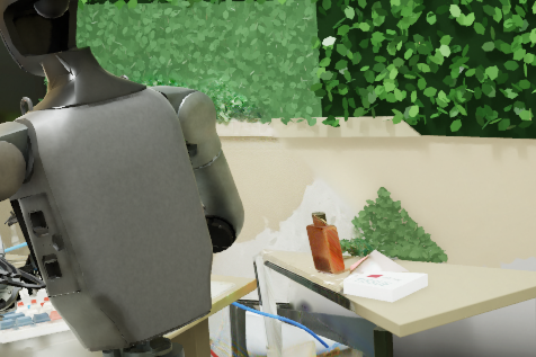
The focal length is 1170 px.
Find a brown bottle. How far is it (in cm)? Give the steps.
Pixel: (327, 256)
Endpoints: (319, 220), (331, 273)
Apparent span = √((331 − 319)² + (273 − 220)²) = 54 px
Actual span ≈ 8.8 cm
Distance = focal length × actual span / apparent span = 1170 × 8.8 / 54 = 190.7 cm
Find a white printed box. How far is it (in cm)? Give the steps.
Pixel: (389, 284)
Endpoints: (351, 270), (427, 284)
Apparent span = √((427 − 351)² + (284 − 270)²) = 77 px
Actual span ≈ 11.9 cm
Distance = focal length × actual span / apparent span = 1170 × 11.9 / 77 = 180.8 cm
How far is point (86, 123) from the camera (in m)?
1.327
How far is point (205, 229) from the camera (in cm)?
143.1
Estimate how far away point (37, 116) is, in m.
1.317
